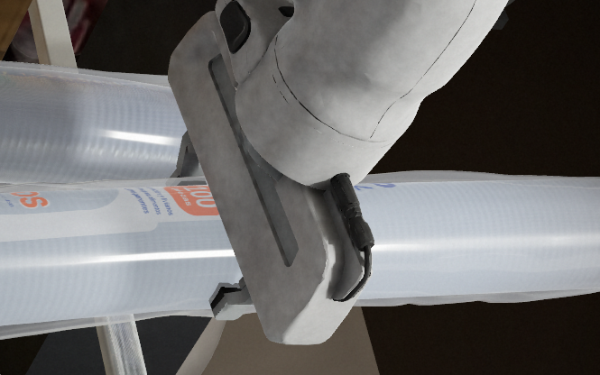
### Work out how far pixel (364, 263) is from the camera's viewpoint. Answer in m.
1.41

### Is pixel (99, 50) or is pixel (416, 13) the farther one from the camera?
pixel (99, 50)

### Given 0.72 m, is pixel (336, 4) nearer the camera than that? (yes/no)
No

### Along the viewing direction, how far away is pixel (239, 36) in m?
1.45

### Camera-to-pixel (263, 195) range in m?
1.46

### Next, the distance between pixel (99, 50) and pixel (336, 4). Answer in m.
0.67

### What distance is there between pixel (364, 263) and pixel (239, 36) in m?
0.15

